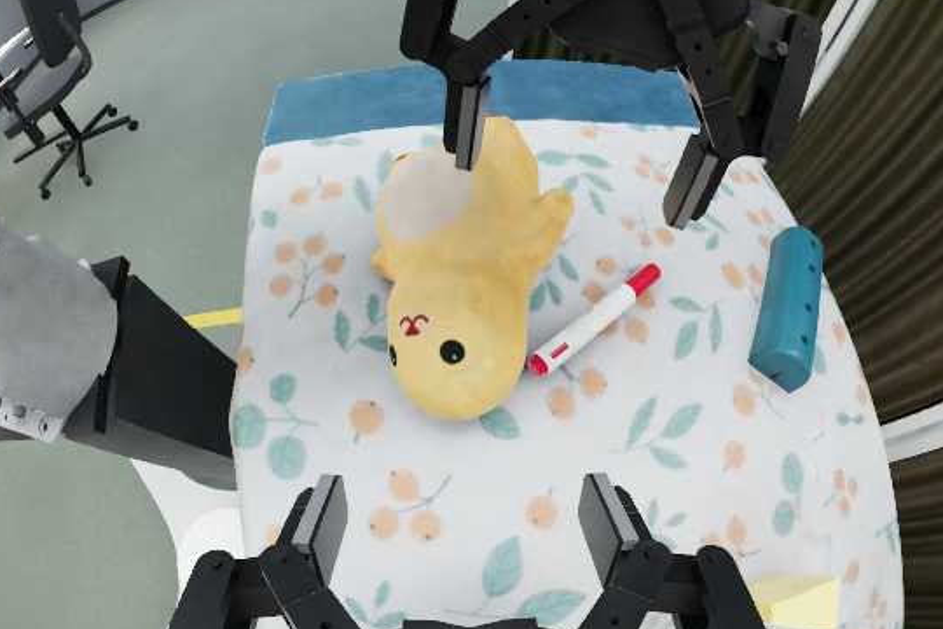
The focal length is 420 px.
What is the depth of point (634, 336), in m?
0.306
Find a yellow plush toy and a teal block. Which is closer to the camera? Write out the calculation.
Yellow plush toy: pixel (460, 259), depth ≈ 22.3 cm
Teal block: pixel (788, 359), depth ≈ 26.3 cm
Comparison: 22.3 < 26.3
Answer: yellow plush toy
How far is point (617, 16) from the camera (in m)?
0.100
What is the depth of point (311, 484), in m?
0.257
